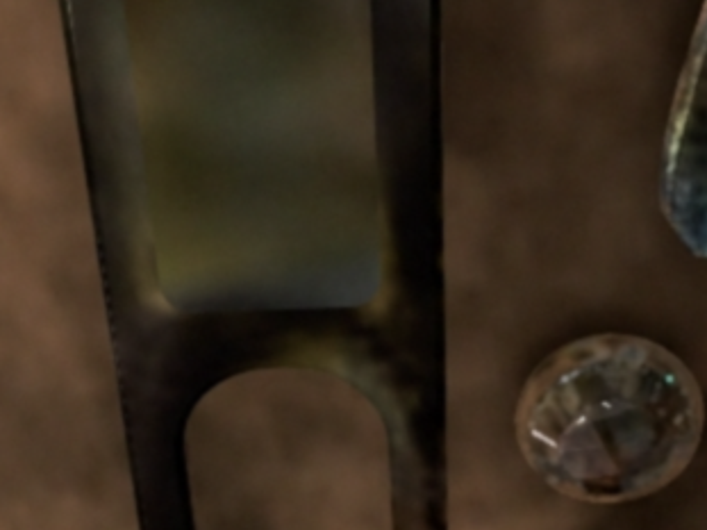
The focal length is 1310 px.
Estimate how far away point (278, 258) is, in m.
0.082
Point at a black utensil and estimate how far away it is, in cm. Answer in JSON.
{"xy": [260, 201], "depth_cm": 8.0}
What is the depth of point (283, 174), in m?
0.079
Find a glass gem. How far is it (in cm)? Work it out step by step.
Pixel: (612, 408)
Edges: (516, 418), (704, 418)
Size in the image = 704 - 516 = 188 px
True size ≈ 1.8 cm
Distance from the camera = focal length · true size / size in the image = 1310 · 1.8 / 188 = 12.5 cm
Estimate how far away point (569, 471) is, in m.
0.127
